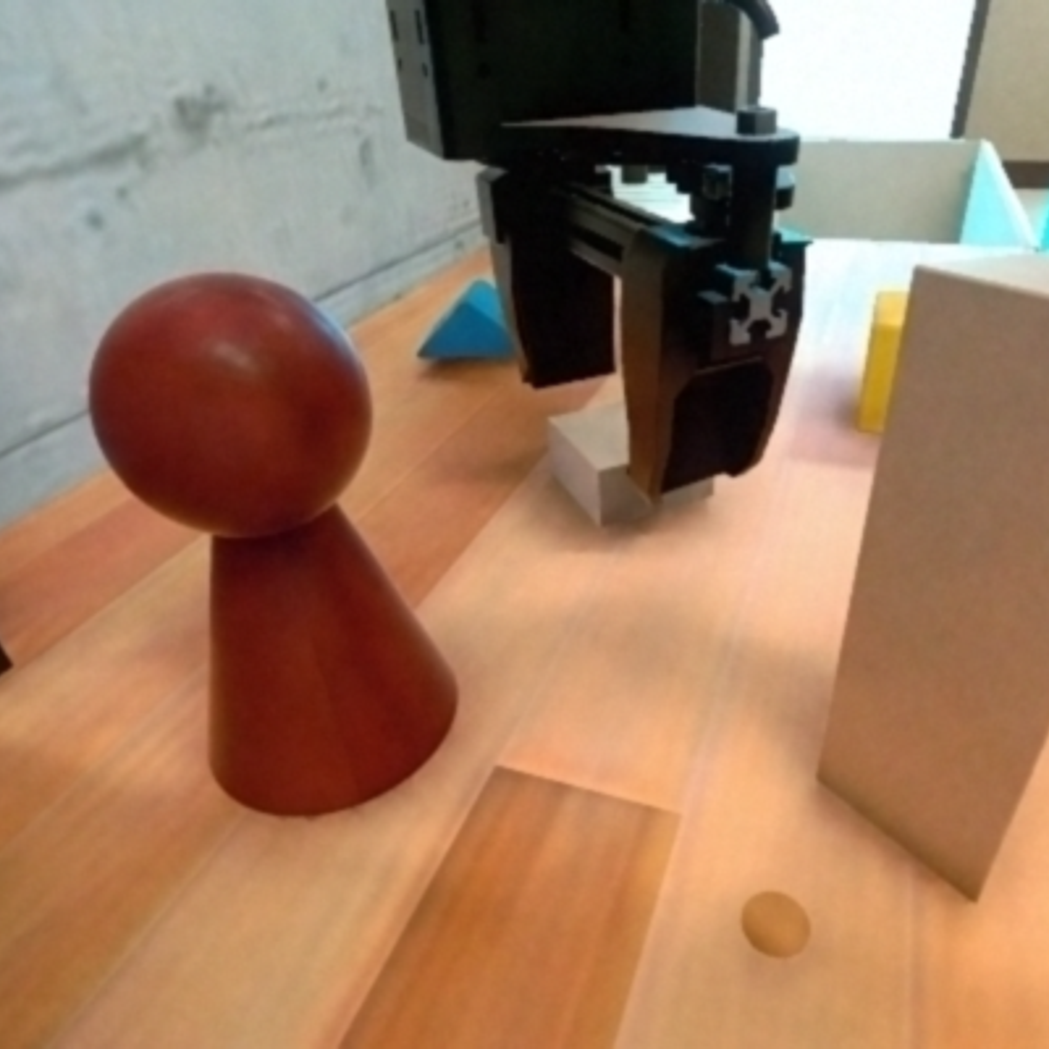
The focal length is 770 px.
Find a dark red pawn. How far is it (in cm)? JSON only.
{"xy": [268, 423], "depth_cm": 8.3}
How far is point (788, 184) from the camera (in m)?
0.12
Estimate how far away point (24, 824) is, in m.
0.11
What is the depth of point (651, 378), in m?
0.13
